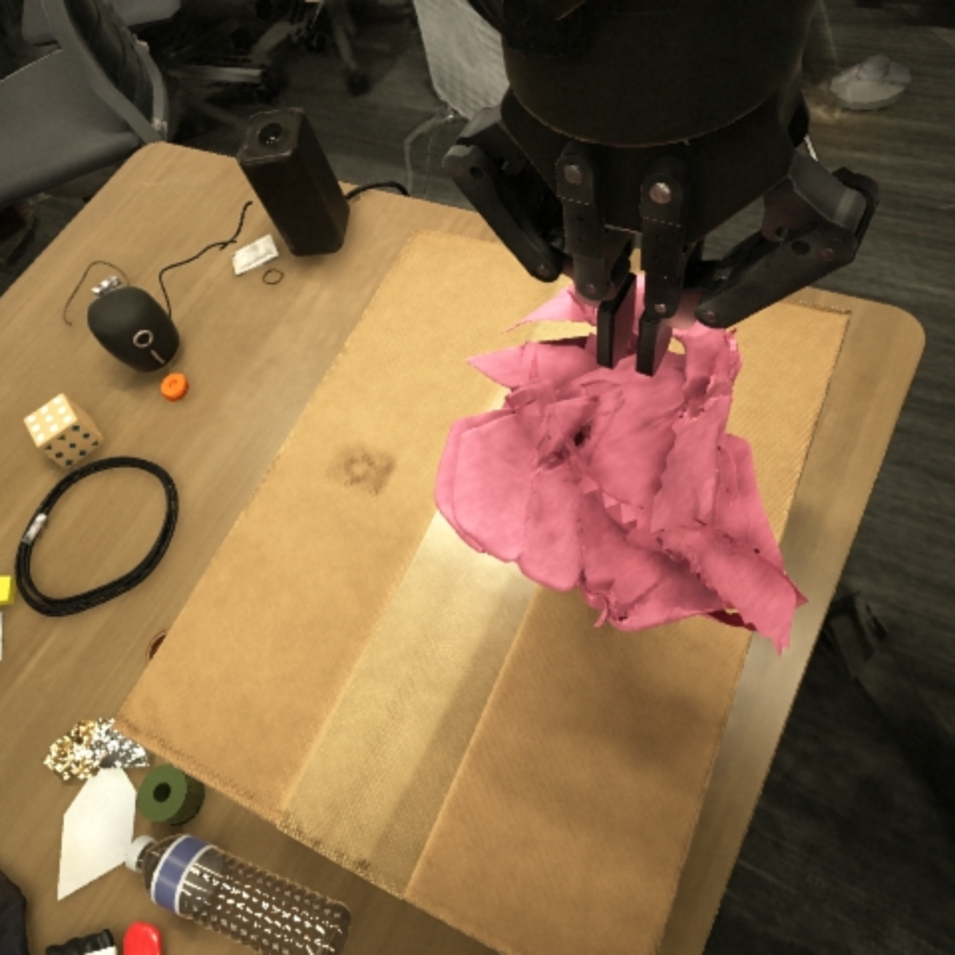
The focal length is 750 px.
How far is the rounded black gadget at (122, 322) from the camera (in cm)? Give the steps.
Physical span ≈ 9.1 cm
Endpoints: (105, 347), (146, 290)
Span in pixels = √((146 - 105)² + (347 - 290)²) = 70 px
Depth = focal length · physical span / span in pixels = 750 · 9.1 / 70 = 97.5 cm
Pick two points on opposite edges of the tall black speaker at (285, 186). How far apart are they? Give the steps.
Physical span ≈ 11.0 cm
Endpoints: (258, 200), (330, 166)
Span in pixels = √((330 - 258)² + (200 - 166)²) = 80 px
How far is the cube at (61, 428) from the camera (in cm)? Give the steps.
Physical span ≈ 7.8 cm
Endpoints: (45, 405), (81, 458)
Span in pixels = √((81 - 45)² + (458 - 405)²) = 64 px
Depth = focal length · physical span / span in pixels = 750 · 7.8 / 64 = 91.4 cm
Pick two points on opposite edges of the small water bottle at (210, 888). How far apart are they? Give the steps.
Physical span ≈ 19.8 cm
Endpoints: (139, 856), (343, 947)
Span in pixels = √((343 - 139)² + (947 - 856)²) = 223 px
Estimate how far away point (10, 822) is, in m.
0.755
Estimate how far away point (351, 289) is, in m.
1.005
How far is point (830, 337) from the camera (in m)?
0.511
